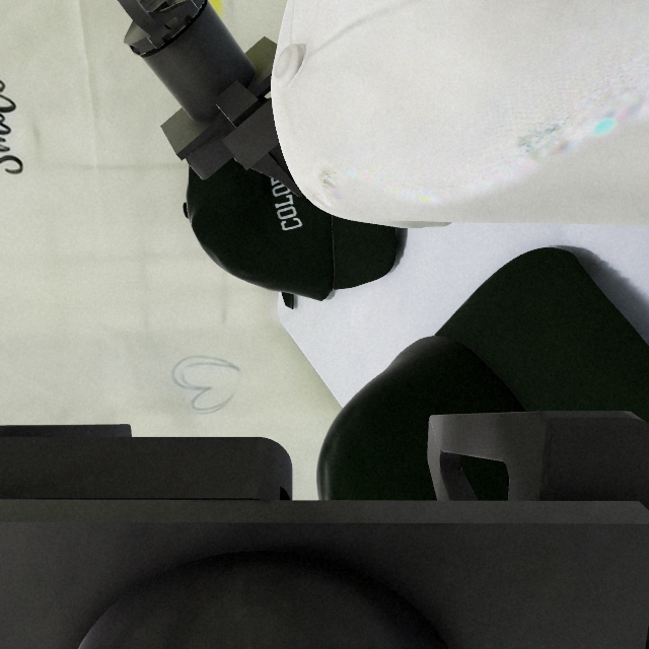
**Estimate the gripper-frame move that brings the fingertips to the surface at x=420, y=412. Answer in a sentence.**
It's 0.072 m to the right, 0.042 m down and 0.139 m forward.

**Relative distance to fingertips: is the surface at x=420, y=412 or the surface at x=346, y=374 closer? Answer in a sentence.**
Closer one's the surface at x=420, y=412.

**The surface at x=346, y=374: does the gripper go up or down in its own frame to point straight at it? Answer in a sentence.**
Go down.

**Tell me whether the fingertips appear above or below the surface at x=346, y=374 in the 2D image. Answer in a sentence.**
The fingertips appear below the surface at x=346, y=374 in the 2D image.

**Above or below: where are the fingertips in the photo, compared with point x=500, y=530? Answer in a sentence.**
The fingertips appear above point x=500, y=530 in the photo.

